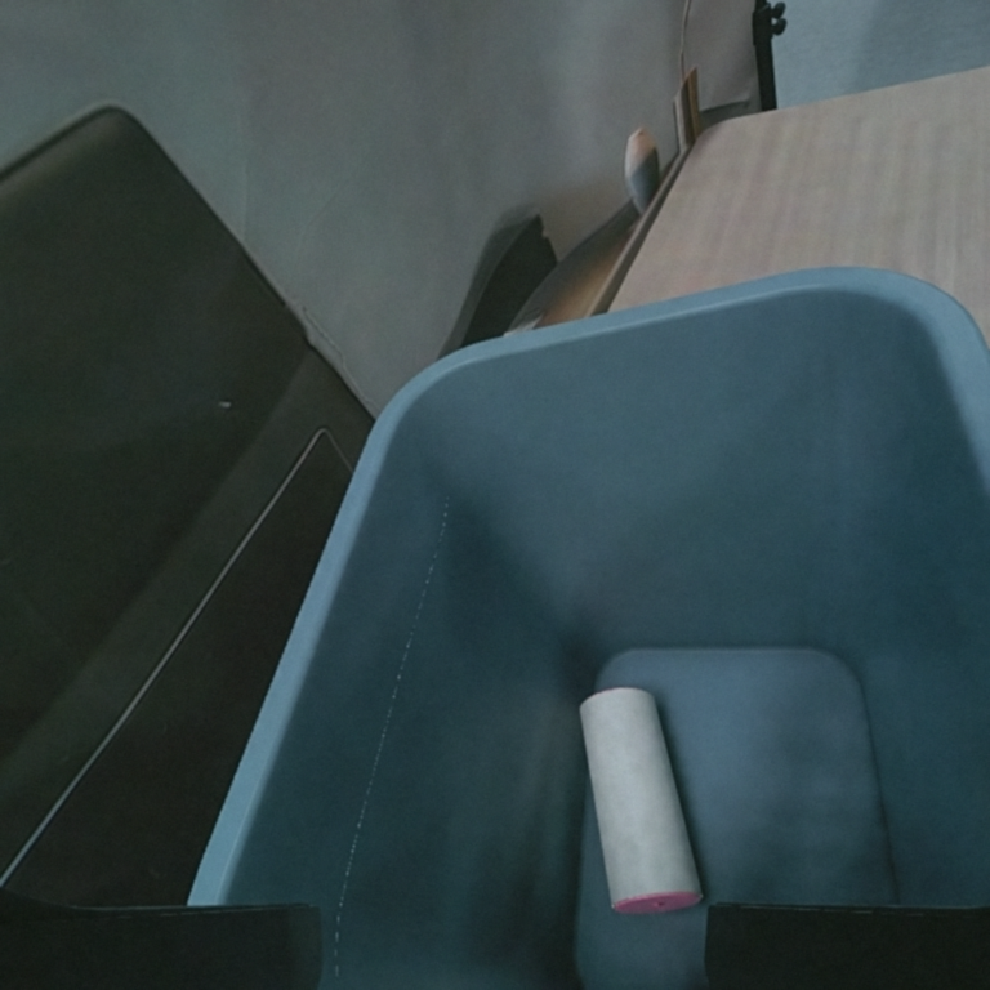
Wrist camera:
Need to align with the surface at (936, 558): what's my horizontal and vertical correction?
127mm to the right, 35mm up

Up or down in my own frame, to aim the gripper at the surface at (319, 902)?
down

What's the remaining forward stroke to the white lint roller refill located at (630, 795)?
199mm

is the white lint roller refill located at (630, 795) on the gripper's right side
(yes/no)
yes

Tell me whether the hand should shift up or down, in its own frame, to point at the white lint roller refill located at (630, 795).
down

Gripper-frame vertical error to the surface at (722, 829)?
143mm down

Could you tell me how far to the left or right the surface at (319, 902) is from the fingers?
53mm to the left

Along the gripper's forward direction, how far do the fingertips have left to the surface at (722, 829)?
208mm

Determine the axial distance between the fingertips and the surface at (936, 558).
94mm

